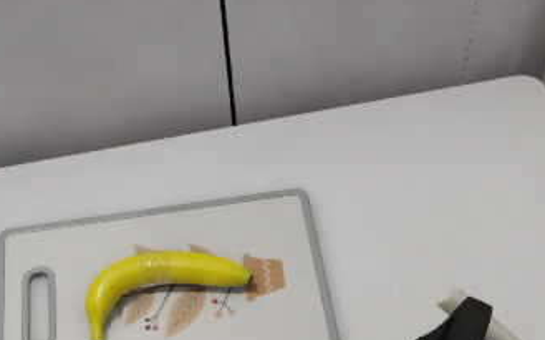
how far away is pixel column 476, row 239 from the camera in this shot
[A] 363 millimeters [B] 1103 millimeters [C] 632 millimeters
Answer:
B
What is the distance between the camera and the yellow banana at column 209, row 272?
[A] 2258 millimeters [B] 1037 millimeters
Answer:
B
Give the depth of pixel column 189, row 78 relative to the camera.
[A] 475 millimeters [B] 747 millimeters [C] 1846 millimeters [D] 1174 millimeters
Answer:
D
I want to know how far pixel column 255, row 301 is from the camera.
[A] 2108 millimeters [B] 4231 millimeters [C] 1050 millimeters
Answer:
C
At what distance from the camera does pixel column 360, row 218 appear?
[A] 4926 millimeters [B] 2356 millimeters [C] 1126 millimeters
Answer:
C
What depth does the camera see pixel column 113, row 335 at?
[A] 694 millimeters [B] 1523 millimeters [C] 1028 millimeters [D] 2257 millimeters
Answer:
C
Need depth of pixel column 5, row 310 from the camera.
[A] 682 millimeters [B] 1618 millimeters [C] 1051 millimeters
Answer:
C
